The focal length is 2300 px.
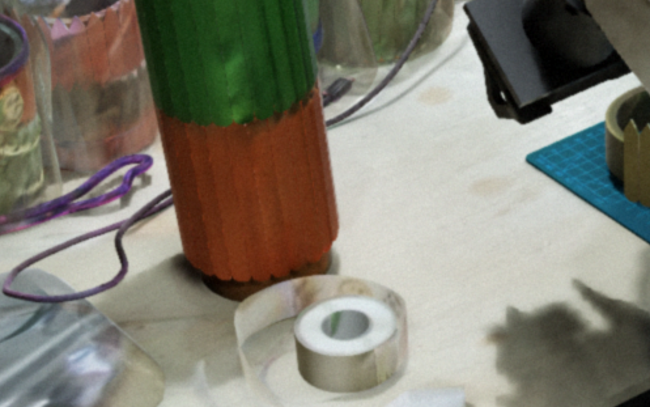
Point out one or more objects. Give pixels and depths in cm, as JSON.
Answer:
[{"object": "roll", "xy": [345, 334], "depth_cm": 136.7}]

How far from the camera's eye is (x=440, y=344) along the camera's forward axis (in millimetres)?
1368

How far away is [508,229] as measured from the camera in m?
1.463

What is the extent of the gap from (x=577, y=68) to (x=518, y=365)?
19.4 cm

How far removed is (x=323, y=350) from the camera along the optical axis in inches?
52.24

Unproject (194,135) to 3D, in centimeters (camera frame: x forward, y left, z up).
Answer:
(134.7, 7.6, 4.0)

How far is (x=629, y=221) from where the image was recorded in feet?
4.772

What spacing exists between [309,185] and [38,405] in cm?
20.7

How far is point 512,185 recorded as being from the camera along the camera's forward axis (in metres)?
1.505

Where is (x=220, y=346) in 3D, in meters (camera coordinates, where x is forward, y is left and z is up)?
(1.384, 0.063, -0.085)

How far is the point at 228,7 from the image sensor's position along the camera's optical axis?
129.3 cm

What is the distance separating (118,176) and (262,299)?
208 mm

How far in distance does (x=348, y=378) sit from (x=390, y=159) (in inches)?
9.90

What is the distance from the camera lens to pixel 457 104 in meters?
1.595

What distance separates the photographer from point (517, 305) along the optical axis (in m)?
1.394
